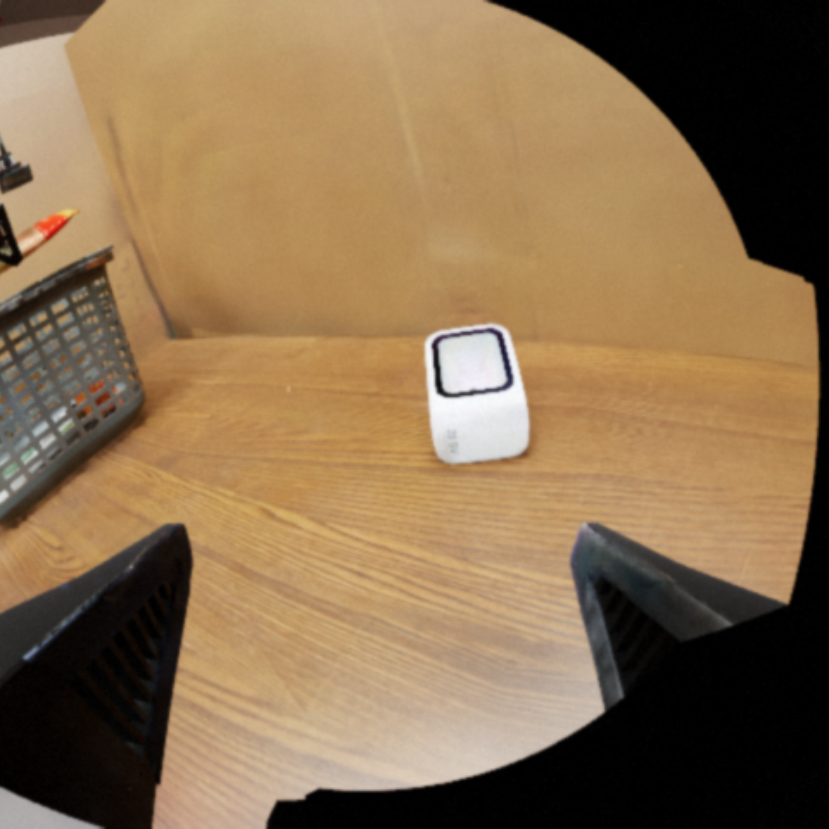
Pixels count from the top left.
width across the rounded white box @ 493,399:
8.8 cm
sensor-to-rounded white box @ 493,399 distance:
39.1 cm
